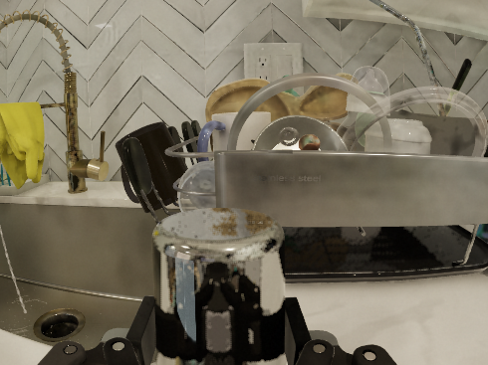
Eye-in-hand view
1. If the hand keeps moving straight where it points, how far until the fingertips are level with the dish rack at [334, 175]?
10.3 centimeters
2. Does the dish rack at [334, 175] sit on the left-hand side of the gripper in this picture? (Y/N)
N
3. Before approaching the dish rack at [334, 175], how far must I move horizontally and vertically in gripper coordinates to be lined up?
right 8.8 centimeters / up 4.9 centimeters
